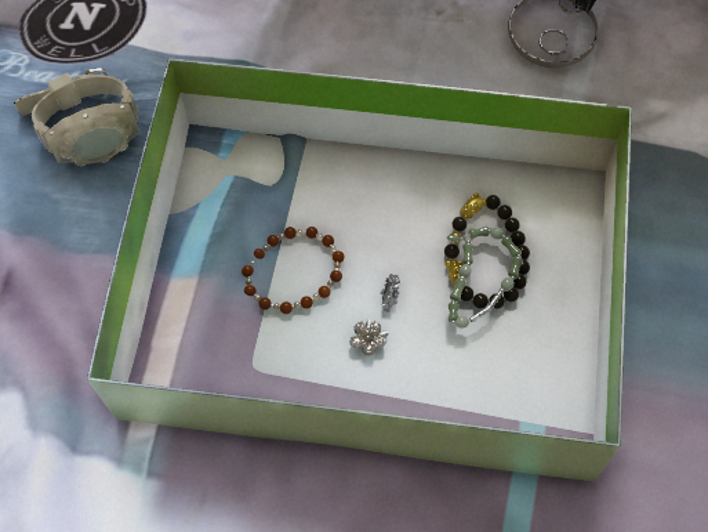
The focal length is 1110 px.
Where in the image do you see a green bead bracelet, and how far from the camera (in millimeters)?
(457, 296), 645 millimeters

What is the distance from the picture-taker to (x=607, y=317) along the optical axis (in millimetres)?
621

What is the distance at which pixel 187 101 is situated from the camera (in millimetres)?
688

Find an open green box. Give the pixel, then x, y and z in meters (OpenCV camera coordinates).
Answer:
(515, 147), at (0.100, -0.073, 0.683)

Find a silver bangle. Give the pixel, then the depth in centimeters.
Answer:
[595,25], 73.6 centimeters

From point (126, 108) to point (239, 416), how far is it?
0.214 metres

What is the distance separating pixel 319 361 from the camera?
0.647 m

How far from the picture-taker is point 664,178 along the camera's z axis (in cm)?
69.5

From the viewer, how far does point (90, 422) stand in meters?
0.626

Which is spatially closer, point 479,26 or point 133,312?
point 133,312

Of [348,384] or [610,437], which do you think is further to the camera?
[348,384]

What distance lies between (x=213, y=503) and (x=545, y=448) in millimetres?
182

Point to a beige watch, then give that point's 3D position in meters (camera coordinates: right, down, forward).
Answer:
(104, 125), at (-0.151, -0.085, 0.674)

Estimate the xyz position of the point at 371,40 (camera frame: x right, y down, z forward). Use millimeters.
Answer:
(12, -150, 740)

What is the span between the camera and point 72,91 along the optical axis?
0.709m

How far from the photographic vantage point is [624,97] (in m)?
0.718

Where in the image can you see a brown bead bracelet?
(323,293)

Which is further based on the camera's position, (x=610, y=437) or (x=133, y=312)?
(x=133, y=312)

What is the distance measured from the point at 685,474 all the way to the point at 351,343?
199 millimetres

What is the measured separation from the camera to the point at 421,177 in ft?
2.280

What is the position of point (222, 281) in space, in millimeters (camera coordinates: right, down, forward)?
(-78, 9, 667)

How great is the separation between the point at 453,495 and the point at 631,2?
14.14 inches
